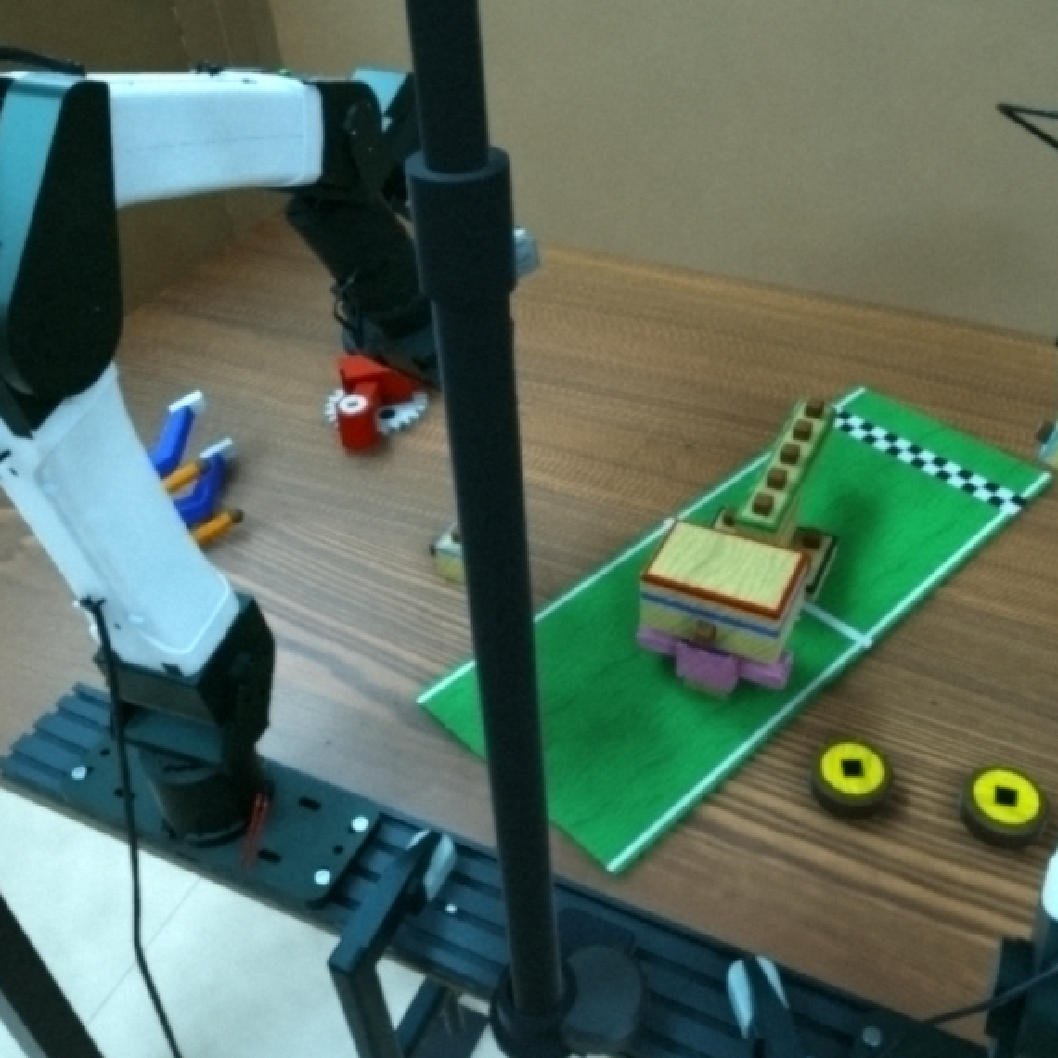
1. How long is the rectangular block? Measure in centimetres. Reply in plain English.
About 9.7 centimetres.
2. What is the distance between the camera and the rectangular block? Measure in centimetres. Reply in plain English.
Depth: 77.9 centimetres.
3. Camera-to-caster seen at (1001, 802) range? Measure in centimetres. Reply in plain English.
I'd say 73.4 centimetres.
